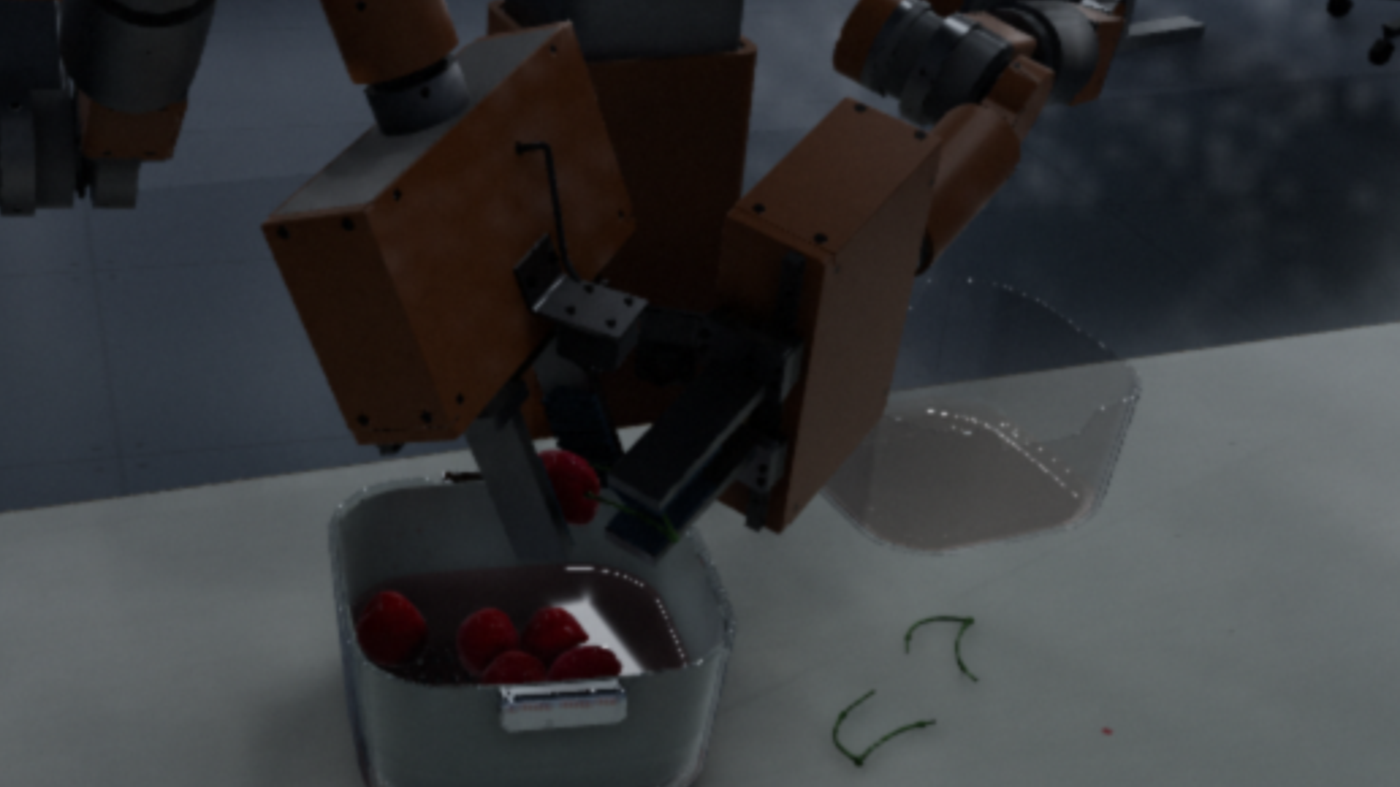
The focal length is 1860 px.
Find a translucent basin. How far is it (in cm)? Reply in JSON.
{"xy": [435, 742], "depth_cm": 69.0}
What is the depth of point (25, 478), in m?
2.41
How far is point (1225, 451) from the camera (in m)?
1.01
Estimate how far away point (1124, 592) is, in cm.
89.0
